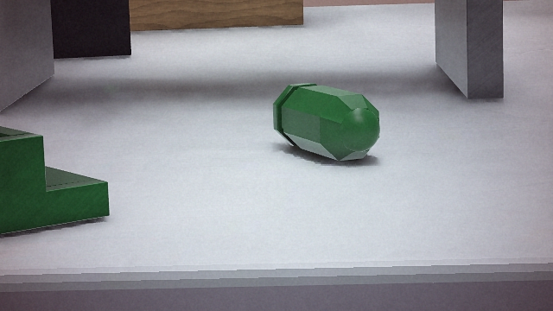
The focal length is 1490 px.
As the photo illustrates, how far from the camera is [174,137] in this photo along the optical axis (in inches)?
17.35

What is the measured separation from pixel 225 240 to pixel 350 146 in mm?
87

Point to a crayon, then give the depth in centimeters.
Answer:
[341,130], 38.0 centimeters

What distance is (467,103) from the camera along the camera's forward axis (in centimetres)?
49.4

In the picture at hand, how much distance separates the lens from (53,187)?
32.0cm

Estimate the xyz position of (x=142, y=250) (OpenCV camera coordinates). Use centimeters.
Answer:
(-2.7, 1.9, 29.5)

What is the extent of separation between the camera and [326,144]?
38.5 cm

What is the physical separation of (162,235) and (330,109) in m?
0.089

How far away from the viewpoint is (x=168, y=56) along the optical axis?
2.251 feet

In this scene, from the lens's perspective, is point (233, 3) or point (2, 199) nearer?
point (2, 199)

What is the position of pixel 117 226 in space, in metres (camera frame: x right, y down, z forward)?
(-0.034, 0.015, 0.319)

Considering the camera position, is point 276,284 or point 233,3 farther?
point 233,3

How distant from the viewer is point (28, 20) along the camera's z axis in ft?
1.846

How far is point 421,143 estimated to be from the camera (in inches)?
16.31

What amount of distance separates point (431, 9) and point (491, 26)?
17.41 inches

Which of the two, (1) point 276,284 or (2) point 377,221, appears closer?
(1) point 276,284

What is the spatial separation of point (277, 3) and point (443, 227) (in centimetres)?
53.4

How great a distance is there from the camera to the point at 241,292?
281mm
